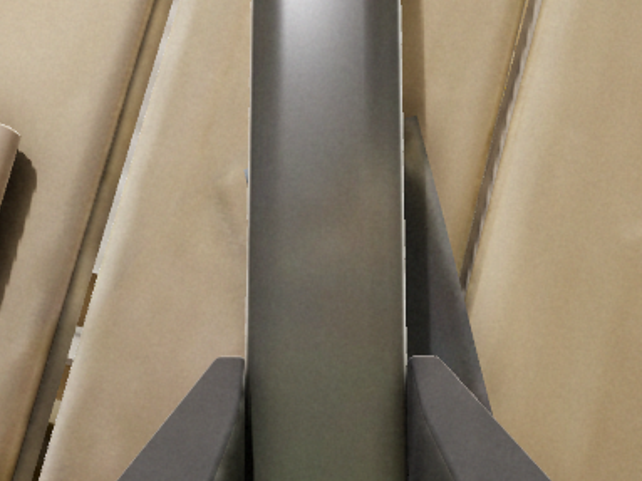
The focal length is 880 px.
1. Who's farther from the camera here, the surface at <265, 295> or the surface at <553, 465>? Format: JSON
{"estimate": "surface at <553, 465>"}
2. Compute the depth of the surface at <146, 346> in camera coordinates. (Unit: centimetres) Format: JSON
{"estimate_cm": 22.3}
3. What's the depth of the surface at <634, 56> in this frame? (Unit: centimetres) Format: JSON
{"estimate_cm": 24.4}
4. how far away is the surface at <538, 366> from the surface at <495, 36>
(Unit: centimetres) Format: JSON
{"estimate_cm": 8.9}
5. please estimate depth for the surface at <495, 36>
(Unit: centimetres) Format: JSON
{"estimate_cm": 24.0}
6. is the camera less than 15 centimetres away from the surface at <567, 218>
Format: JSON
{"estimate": false}
